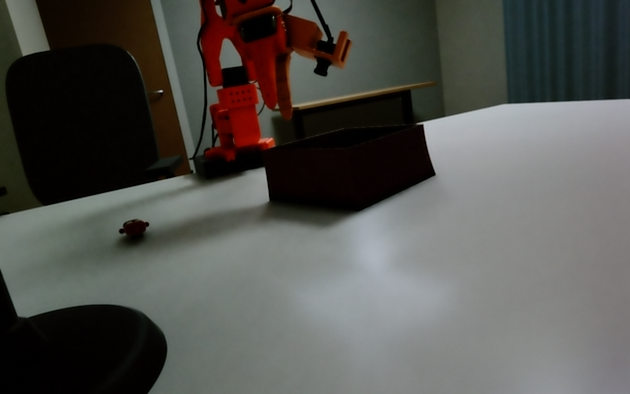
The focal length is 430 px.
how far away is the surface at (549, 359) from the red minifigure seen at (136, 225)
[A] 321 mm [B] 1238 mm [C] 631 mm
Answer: A
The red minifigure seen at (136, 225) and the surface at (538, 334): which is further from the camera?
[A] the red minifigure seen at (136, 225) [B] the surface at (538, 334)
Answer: A
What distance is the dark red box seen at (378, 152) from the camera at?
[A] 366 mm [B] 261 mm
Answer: A
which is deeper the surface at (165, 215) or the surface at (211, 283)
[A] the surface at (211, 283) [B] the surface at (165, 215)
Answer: B
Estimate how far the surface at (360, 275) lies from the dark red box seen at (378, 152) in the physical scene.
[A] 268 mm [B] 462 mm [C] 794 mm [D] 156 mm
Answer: D
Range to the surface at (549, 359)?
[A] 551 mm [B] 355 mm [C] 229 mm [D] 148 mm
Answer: D
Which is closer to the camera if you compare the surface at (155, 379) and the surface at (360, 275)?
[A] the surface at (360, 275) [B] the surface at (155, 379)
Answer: B
